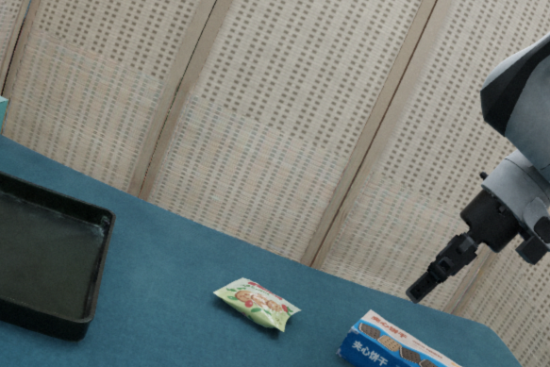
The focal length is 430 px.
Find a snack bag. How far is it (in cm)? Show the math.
Pixel: (278, 313)
Edges: (226, 285), (286, 320)
Span in pixels = √((286 - 226)² + (320 - 285)²) = 69 px
Physical span ≈ 10.4 cm
Depth = focal length × physical span / span in pixels = 430 × 10.4 / 69 = 64.8 cm
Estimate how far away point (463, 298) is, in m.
1.249
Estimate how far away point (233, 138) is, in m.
1.055
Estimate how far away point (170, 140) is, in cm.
103.7
